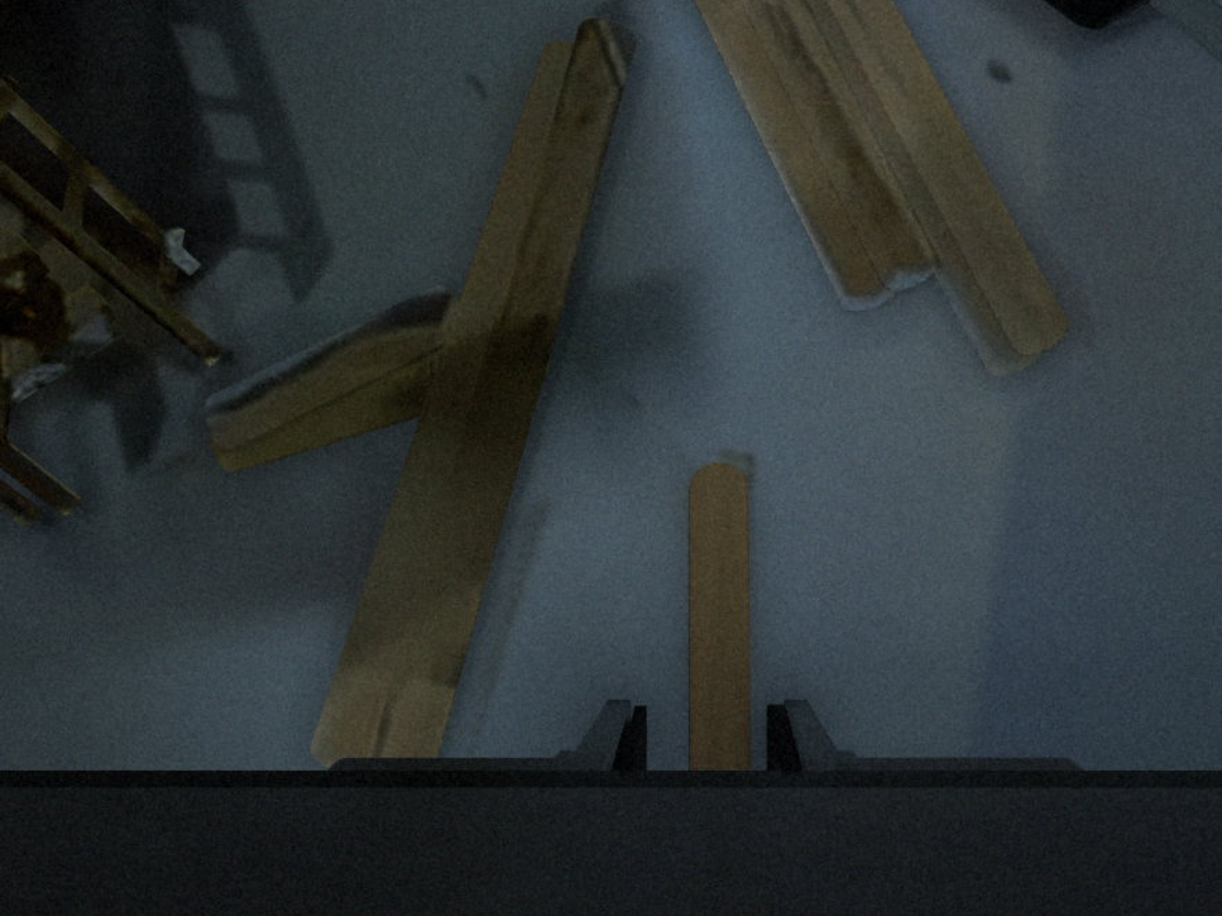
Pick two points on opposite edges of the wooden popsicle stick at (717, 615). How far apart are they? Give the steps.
Real span ≈ 1.1 cm
Edges: (688, 615), (749, 615)
Span in the image = 749 - 688 = 61 px
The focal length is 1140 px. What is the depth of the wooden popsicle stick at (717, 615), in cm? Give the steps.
Depth = focal length · real span / span in the image = 1140 · 1.1 / 61 = 20.6 cm
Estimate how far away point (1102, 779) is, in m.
0.104
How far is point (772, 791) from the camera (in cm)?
10.1
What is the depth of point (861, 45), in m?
0.216
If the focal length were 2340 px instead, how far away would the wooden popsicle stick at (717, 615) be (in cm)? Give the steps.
Depth = focal length · real span / span in the image = 2340 · 1.1 / 61 = 42.2 cm
